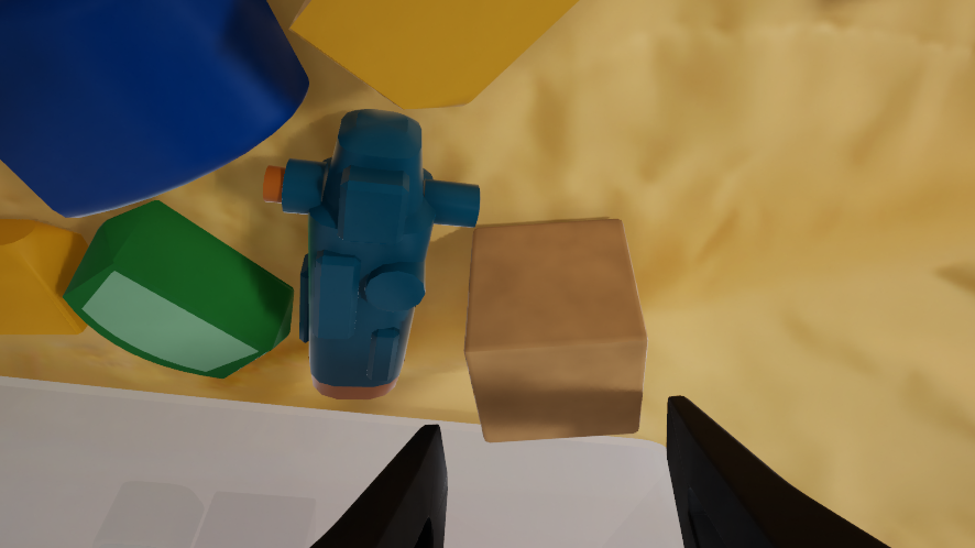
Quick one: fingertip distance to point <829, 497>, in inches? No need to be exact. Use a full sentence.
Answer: From the end effector fingertips to point <829, 497> it is 6in.
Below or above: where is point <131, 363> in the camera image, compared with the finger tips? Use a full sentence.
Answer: Point <131, 363> appears above the finger tips in the camera image.
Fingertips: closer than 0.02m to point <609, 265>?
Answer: nope
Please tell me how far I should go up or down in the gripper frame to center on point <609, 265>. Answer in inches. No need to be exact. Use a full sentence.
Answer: The gripper's vertical error to point <609, 265>, expressed in its own frame, is 1in up.
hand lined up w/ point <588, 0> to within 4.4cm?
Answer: nope
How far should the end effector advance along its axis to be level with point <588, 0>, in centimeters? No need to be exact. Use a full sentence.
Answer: The forward distance from the fingertips along the gripper's pointing direction to point <588, 0> is 1cm.
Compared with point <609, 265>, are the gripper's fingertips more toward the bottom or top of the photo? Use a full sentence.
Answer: The gripper's fingertips are closer to the bottom edge than point <609, 265>.
